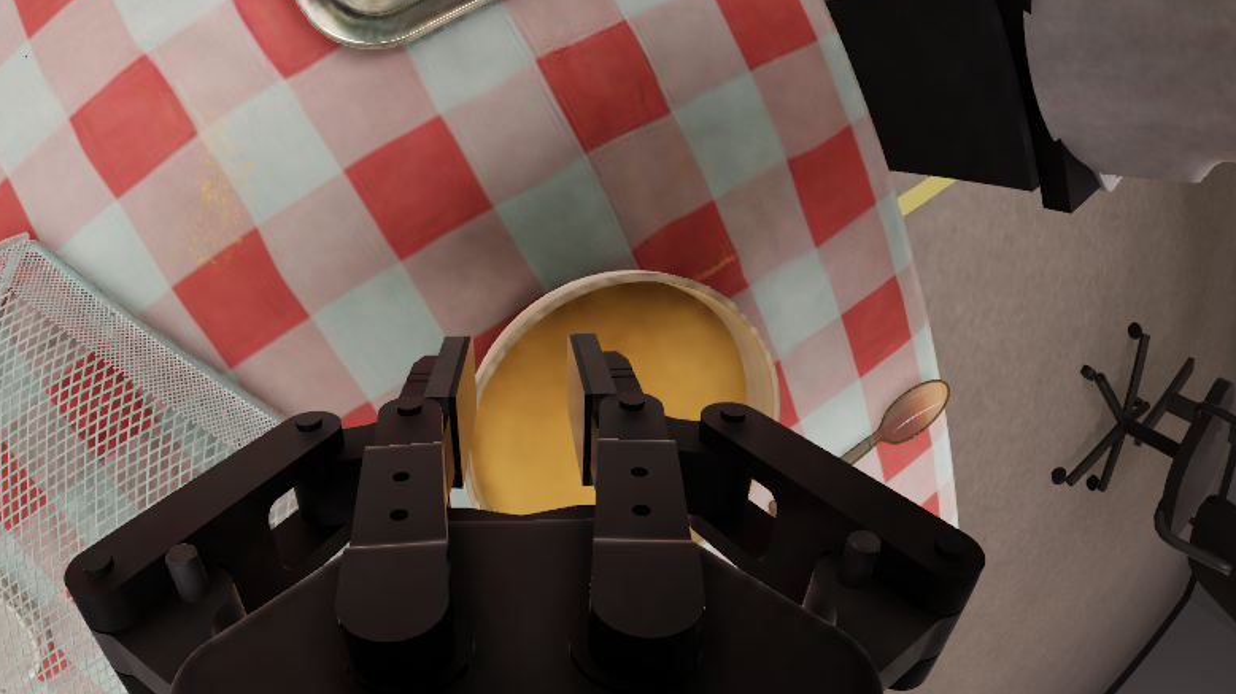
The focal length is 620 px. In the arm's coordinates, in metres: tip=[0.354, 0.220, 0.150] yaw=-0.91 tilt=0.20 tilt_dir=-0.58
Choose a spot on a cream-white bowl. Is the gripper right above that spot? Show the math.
Cream-white bowl: pixel (768, 394)
Spot straight below the gripper: (476, 296)
Gap right in the picture ~ 0.099 m
Gap up in the picture ~ -0.031 m
Picture right, in the arm's axes = (cos(yaw), sin(yaw)) = (cos(-0.91), sin(-0.91)) = (0.614, -0.790)
Picture up, in the arm's axes = (-sin(yaw), cos(yaw)) = (0.790, 0.614)
Move = gap right * picture right + gap up * picture up = 0.099 * (0.614, -0.790) + (-0.031) * (0.790, 0.614) = (0.036, -0.097) m
Target = tip + move = (0.354, 0.220) + (0.036, -0.097) = (0.390, 0.123) m
Length of the move = sqrt(0.036**2 + (-0.097)**2) = 0.103 m
Lined up (within 0.02 m)? 0.103 >= 0.02, so no
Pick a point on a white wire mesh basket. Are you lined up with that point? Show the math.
White wire mesh basket: pixel (45, 253)
Spot straight below the gripper: (476, 296)
Gap right in the picture ~ -0.174 m
Gap up in the picture ~ 0.035 m
Picture right, in the arm's axes = (cos(yaw), sin(yaw)) = (cos(-0.91), sin(-0.91)) = (0.614, -0.790)
Picture up, in the arm's axes = (-sin(yaw), cos(yaw)) = (0.790, 0.614)
Move = gap right * picture right + gap up * picture up = -0.174 * (0.614, -0.790) + 0.035 * (0.790, 0.614) = (-0.079, 0.159) m
Target = tip + move = (0.354, 0.220) + (-0.079, 0.159) = (0.275, 0.379) m
Length of the move = sqrt((-0.079)**2 + 0.159**2) = 0.178 m
Lined up (within 0.02 m)? 0.178 >= 0.02, so no
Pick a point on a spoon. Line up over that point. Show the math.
Spoon: pixel (920, 399)
Spot straight below the gripper: (476, 296)
Gap right in the picture ~ 0.244 m
Gap up in the picture ~ -0.073 m
Picture right, in the arm's axes = (cos(yaw), sin(yaw)) = (cos(-0.91), sin(-0.91)) = (0.614, -0.790)
Picture up, in the arm's axes = (-sin(yaw), cos(yaw)) = (0.790, 0.614)
Move = gap right * picture right + gap up * picture up = 0.244 * (0.614, -0.790) + (-0.073) * (0.790, 0.614) = (0.092, -0.238) m
Target = tip + move = (0.354, 0.220) + (0.092, -0.238) = (0.446, -0.018) m
Length of the move = sqrt(0.092**2 + (-0.238)**2) = 0.255 m
Lined up to begin with (within 0.02 m)? 0.255 >= 0.02, so no
